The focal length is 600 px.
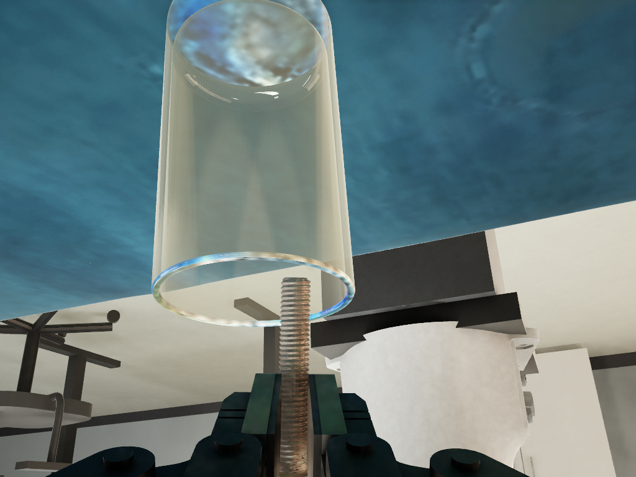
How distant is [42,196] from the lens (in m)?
0.299

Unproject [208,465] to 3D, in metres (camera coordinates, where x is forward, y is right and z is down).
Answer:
(0.101, -0.019, 0.039)

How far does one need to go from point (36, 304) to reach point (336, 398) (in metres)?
0.374

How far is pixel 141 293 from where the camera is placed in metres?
0.427

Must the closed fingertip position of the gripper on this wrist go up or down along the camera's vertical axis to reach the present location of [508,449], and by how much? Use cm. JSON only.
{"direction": "down", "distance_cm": 11.5}

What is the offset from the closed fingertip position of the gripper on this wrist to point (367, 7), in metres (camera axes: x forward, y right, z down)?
(0.049, 0.022, -0.121)

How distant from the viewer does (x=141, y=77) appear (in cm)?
22.2

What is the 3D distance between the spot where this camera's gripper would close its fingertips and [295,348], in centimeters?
1.8

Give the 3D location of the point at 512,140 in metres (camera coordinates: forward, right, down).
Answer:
(0.267, 0.087, -0.044)

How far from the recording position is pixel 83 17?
0.195m

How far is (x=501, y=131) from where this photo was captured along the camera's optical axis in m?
0.260

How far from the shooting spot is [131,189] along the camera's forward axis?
29.5 centimetres

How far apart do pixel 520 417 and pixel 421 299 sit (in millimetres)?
117

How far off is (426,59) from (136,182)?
5.95 inches

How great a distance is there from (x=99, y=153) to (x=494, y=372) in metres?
0.337

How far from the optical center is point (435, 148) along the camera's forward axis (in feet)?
0.888

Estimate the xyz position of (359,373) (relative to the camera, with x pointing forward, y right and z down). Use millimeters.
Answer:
(493, 34, 112)

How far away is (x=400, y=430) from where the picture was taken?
450mm

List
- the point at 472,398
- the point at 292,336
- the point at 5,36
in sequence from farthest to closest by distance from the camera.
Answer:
the point at 472,398 > the point at 5,36 > the point at 292,336

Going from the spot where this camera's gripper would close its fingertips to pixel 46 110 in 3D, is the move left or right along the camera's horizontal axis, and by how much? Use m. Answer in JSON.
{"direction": "left", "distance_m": 0.103}

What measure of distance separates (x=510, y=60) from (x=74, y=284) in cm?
31.7

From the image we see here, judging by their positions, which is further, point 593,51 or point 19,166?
point 19,166

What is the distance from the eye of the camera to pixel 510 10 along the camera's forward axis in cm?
19.9

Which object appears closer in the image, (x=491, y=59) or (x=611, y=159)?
(x=491, y=59)

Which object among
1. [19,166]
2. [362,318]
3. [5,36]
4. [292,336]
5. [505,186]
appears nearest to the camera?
[292,336]

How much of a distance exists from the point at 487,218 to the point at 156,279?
23.1 cm

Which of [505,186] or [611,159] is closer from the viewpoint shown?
[611,159]
